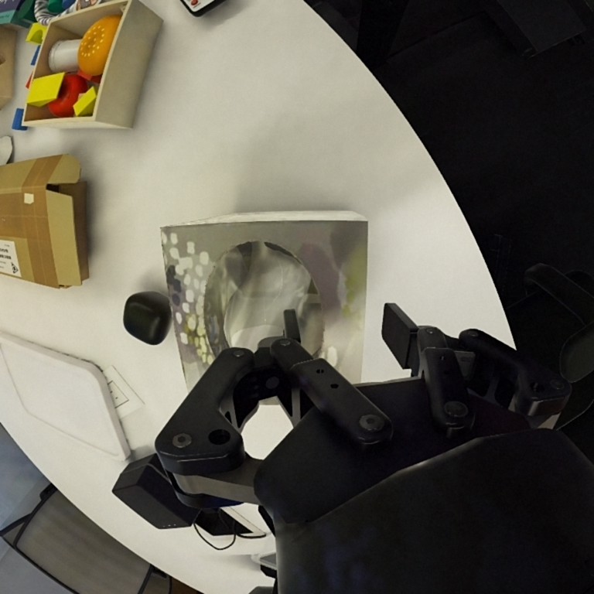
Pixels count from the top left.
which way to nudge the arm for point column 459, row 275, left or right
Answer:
Right, that's it.
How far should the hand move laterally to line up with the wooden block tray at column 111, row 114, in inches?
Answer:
7.5 in to the left to line up with the wooden block tray at column 111, row 114.
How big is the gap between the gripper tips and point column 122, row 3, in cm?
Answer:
34.5 cm from the fingertips.
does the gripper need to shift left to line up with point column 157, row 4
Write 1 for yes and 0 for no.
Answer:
1
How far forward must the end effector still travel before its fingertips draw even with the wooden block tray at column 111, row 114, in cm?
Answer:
11.8 cm from the fingertips.
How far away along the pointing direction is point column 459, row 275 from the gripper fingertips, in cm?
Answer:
9.5 cm or so.
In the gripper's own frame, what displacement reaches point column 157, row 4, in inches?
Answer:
Measured from the fingertips in gripper coordinates, point column 157, row 4 lies 6.6 in to the left, 12.1 in up and 6.1 in forward.
